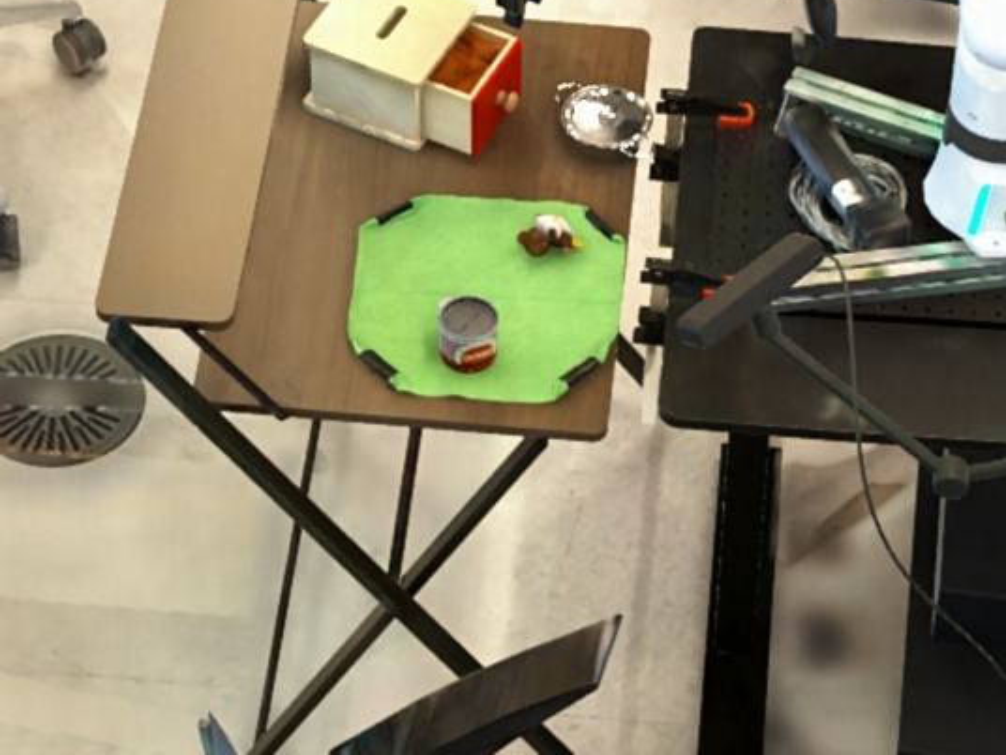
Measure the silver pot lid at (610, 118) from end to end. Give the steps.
Physical size ≈ 9.8 cm
Edge pixels: (566, 118), (652, 118)
Size in pixels = 652 - 566 = 86 px
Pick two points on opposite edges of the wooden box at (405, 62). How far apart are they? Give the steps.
Physical size ≈ 24.6 cm
Edge pixels: (311, 27), (515, 103)
Size in pixels = sqrt((515 - 311)^2 + (103 - 27)^2) = 218 px
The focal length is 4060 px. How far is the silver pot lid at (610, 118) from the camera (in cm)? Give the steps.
Distance = focal length * physical size / size in pixels = 4060 * 9.8 / 86 = 462.7 cm
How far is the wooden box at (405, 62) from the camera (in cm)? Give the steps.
Distance = focal length * physical size / size in pixels = 4060 * 24.6 / 218 = 458.1 cm
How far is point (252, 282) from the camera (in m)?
4.473
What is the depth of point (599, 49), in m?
4.745
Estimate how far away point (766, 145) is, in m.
4.536
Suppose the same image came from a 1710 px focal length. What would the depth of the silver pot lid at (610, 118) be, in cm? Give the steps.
Distance = focal length * physical size / size in pixels = 1710 * 9.8 / 86 = 194.9 cm
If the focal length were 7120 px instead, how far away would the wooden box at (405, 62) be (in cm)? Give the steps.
Distance = focal length * physical size / size in pixels = 7120 * 24.6 / 218 = 803.4 cm
